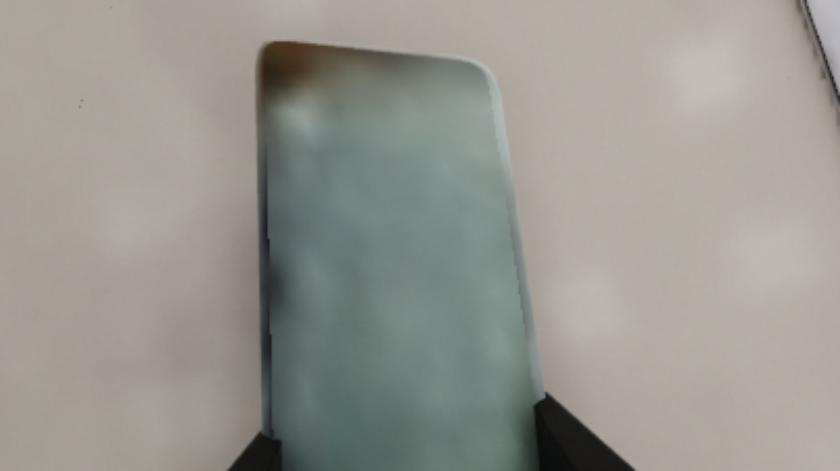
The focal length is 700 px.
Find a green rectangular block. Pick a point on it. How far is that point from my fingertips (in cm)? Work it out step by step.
Where the fingertips would meet: at (408, 431), depth ≈ 11.6 cm
Green rectangular block: at (407, 162), depth ≈ 11.1 cm
Ahead = object depth − fingertip depth = 11.1 − 11.6 = -0.5 cm
Right of the fingertips ≈ 0.0 cm
Down from the fingertips ≈ -4.3 cm
Distance = √(ahead² + right² + down²) = √((-0.5)² + 0.0² + (-4.3)²) = 4.3 cm
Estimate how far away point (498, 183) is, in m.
0.110
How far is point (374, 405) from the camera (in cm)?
10.3
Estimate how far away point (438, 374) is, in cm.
10.4
